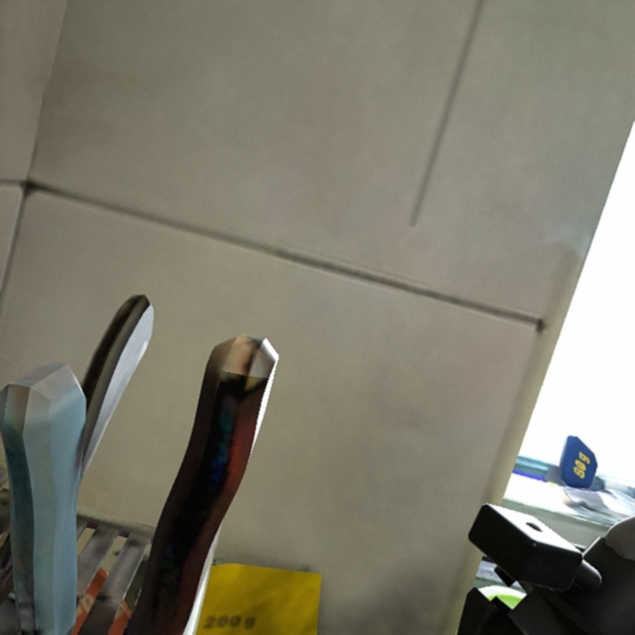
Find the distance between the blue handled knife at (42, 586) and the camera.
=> 22.0 centimeters
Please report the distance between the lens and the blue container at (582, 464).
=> 122.1 centimeters
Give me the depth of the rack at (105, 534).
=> 33.3 centimeters
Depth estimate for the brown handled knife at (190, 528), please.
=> 22.3 centimeters
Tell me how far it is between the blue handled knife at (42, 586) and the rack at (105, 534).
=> 11.5 centimeters
